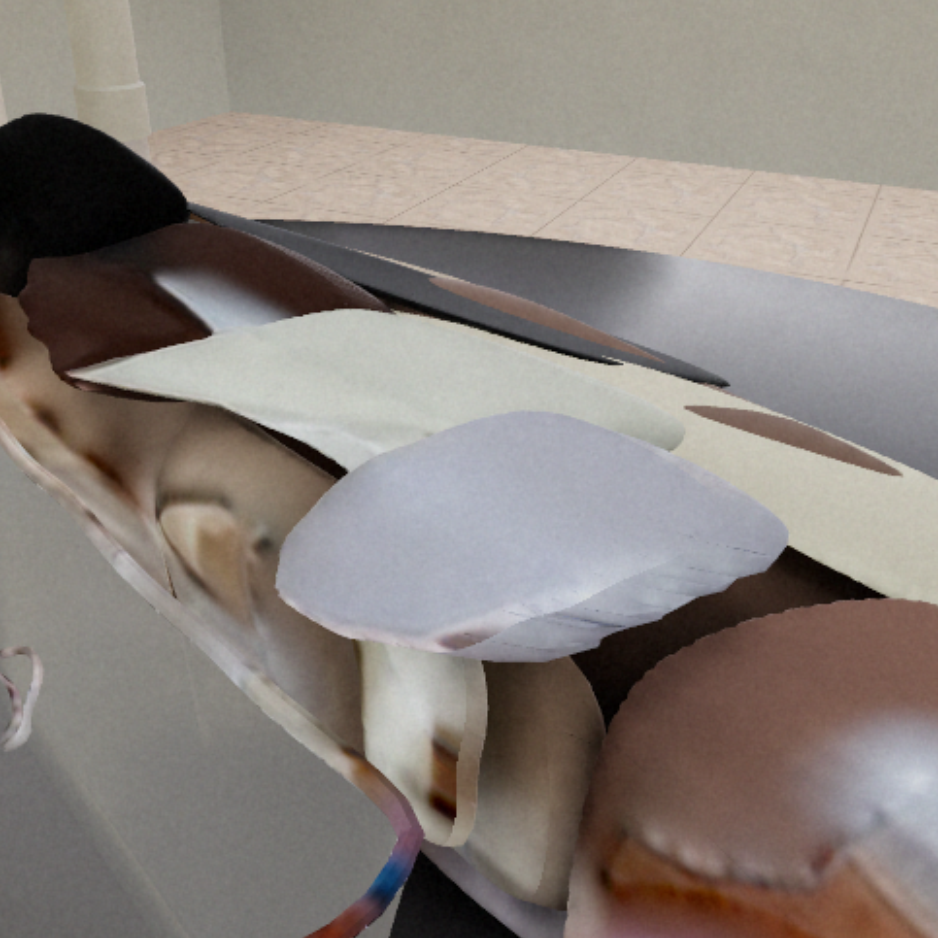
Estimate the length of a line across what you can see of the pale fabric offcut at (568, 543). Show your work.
True size ≈ 5.3 cm
Edges: (313, 507), (762, 571)
Apparent size = √((762 - 313)² + (571 - 507)²) = 454 px
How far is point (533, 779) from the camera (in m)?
0.134
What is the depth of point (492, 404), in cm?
15.3
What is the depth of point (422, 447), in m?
0.140
